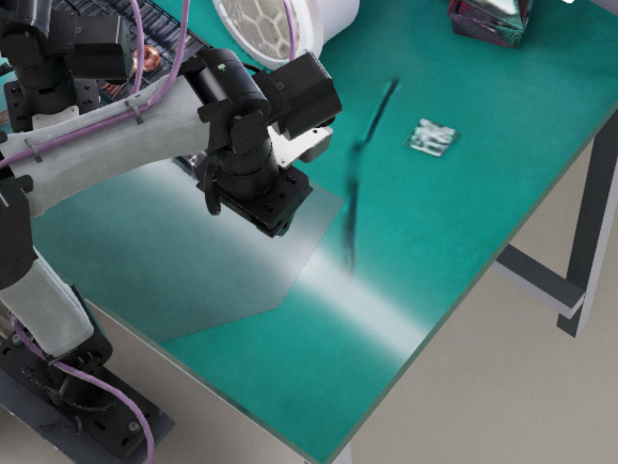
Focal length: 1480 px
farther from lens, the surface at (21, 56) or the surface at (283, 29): The surface at (283, 29).
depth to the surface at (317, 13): 174 cm.
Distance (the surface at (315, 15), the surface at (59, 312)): 51 cm.
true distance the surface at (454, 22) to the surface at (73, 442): 70 cm.
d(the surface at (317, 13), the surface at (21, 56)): 38 cm.
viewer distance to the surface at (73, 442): 163 cm.
